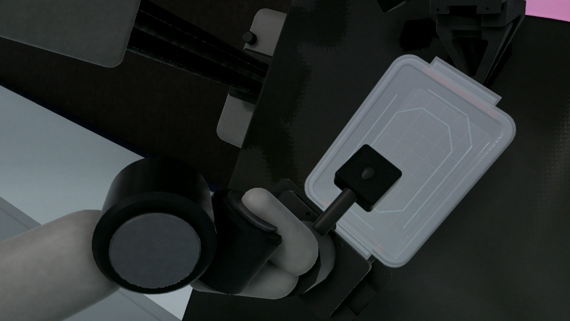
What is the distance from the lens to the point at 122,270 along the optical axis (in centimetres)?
21.5

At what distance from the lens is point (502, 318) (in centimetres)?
48.4

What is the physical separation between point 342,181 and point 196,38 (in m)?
0.707

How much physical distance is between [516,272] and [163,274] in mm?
426

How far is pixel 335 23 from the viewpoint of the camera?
577 mm

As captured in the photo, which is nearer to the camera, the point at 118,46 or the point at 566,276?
the point at 566,276

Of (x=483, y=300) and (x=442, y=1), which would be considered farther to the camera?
(x=483, y=300)

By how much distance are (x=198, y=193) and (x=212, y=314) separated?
0.470 m

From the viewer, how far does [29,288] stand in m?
0.214

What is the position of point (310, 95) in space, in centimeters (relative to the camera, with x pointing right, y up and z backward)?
(3.7, 9.2, -58.9)

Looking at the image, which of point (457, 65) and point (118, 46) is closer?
point (457, 65)

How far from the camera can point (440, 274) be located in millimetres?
513

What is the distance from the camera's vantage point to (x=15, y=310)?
0.702 feet

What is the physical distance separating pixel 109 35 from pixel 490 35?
488 millimetres

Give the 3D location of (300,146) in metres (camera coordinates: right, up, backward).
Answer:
(0.023, 0.019, -0.593)

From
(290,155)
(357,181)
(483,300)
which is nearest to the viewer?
(357,181)

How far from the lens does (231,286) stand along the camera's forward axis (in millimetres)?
270

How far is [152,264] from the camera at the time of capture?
218 mm

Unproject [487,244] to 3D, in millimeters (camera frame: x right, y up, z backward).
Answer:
(241, -99, -493)

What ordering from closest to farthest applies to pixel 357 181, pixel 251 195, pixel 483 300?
pixel 251 195 → pixel 357 181 → pixel 483 300

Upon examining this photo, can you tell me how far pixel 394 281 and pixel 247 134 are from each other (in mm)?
293

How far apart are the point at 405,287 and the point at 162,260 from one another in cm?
39.5

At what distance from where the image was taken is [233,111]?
4.633 feet
